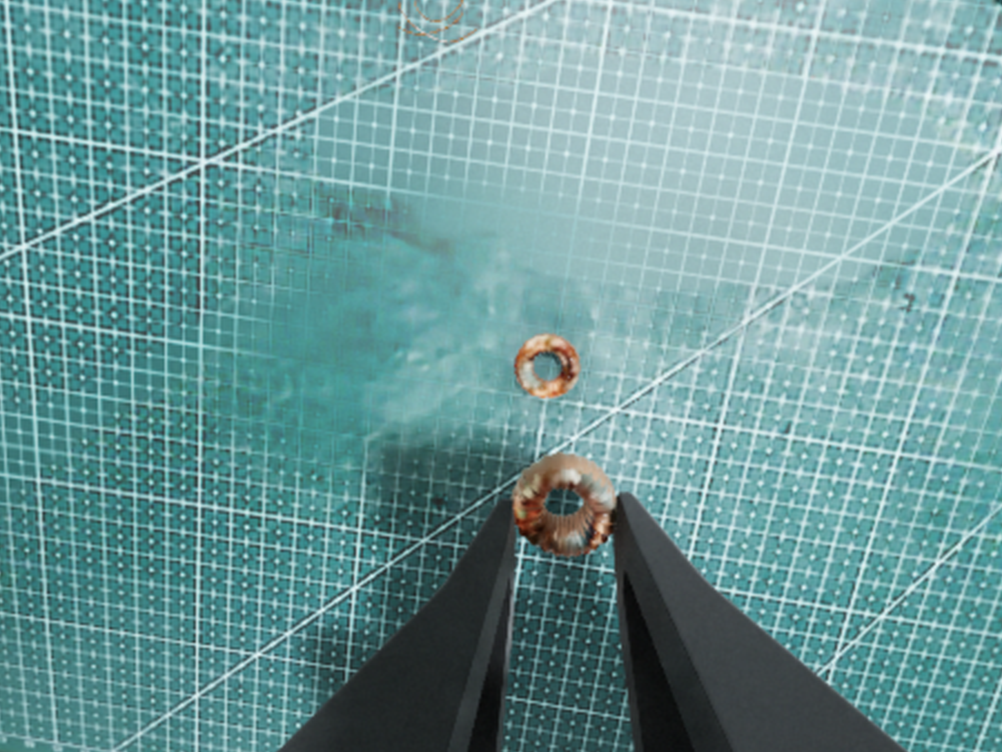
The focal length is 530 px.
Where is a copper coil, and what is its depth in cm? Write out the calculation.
Position in the image: (575, 528)
Opposite edges: (514, 503), (616, 503)
Size in the image = 616 - 514 = 102 px
Physical size ≈ 2.0 cm
Depth = focal length · physical size / size in the image = 530 · 2.0 / 102 = 10.4 cm
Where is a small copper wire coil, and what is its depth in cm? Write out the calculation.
Position in the image: (533, 381)
Opposite edges: (514, 364), (580, 364)
Size in the image = 580 - 514 = 66 px
Physical size ≈ 1.7 cm
Depth = focal length · physical size / size in the image = 530 · 1.7 / 66 = 13.7 cm
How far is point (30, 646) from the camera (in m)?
0.17
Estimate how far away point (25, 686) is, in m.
0.18
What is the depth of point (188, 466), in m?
0.16
